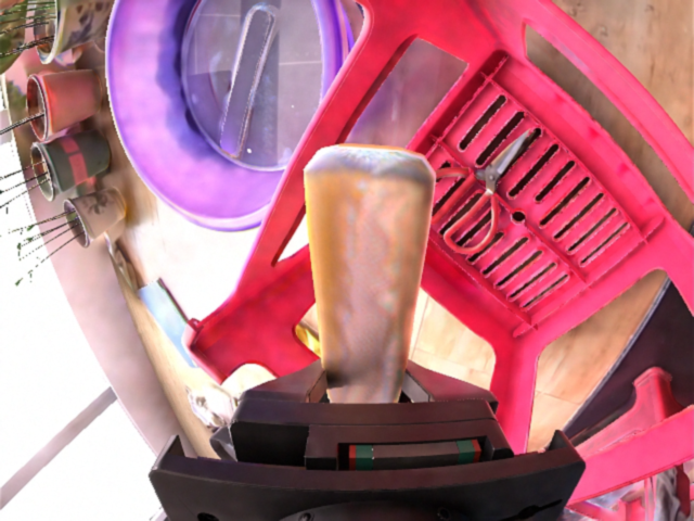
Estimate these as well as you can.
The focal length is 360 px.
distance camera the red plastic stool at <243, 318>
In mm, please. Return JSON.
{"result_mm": 297}
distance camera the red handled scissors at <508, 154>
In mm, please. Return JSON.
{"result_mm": 331}
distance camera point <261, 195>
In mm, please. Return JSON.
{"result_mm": 419}
